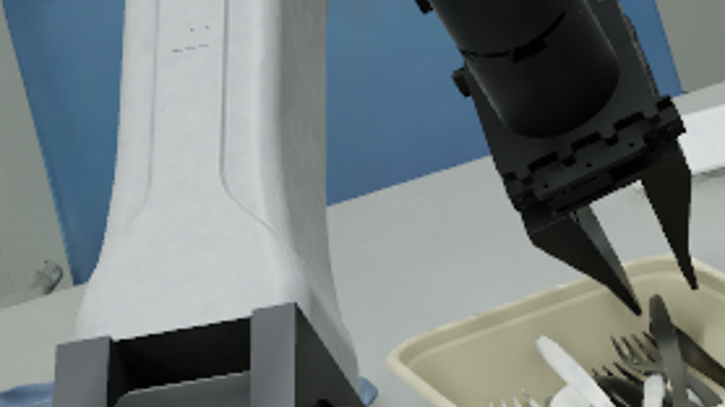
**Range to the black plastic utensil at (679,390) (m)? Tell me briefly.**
1.23 m.

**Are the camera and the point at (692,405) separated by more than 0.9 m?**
yep

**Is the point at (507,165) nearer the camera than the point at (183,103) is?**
nope

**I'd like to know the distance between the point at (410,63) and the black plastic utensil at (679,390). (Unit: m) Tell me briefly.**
approx 0.84 m

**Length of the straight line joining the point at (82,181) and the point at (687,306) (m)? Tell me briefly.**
About 0.82 m apart.

